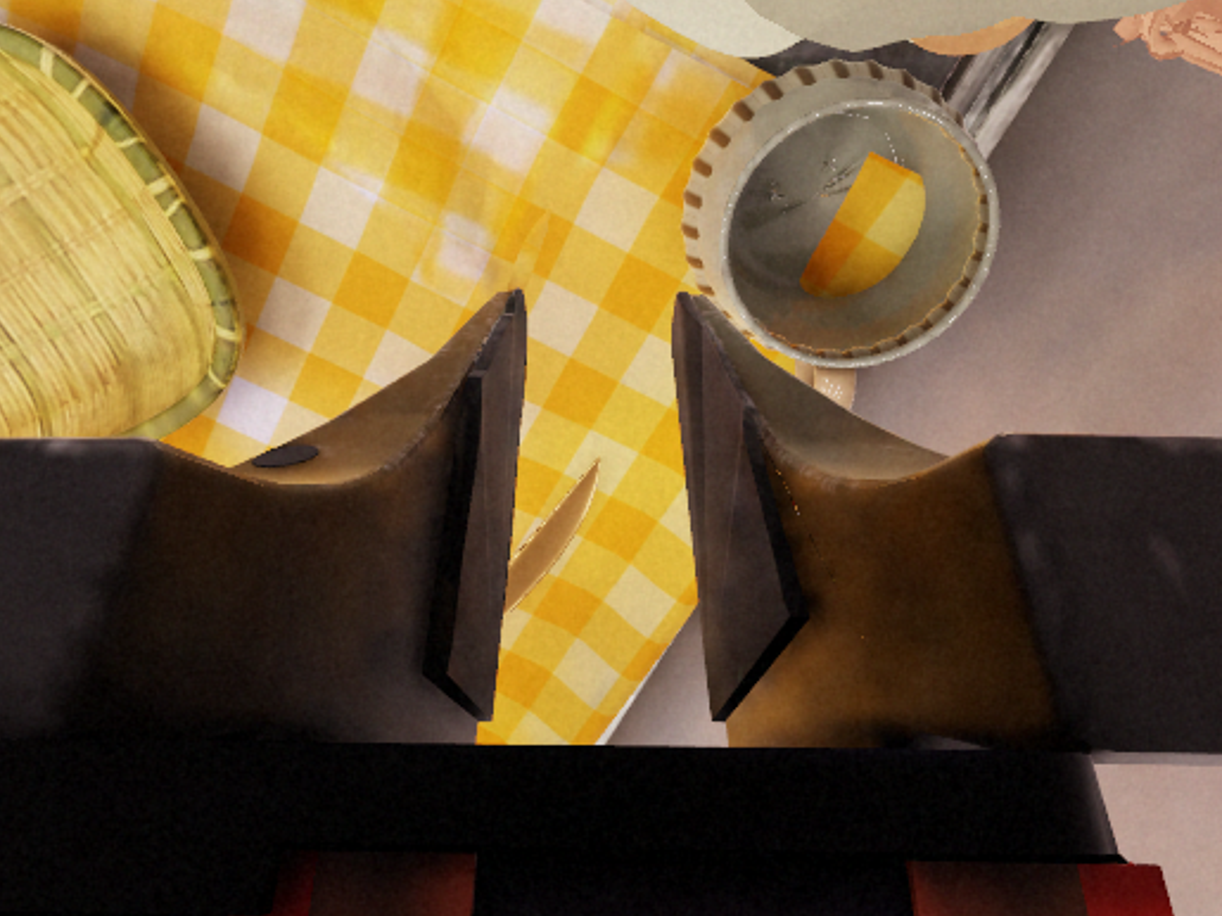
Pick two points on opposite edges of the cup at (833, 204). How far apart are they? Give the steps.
Real size ≈ 10.0 cm
Opposite edges: (733, 104), (951, 322)
Size in the image = √((951 - 733)² + (322 - 104)²) = 308 px
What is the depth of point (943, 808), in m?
0.027
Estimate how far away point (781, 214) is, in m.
0.314
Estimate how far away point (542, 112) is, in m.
0.305
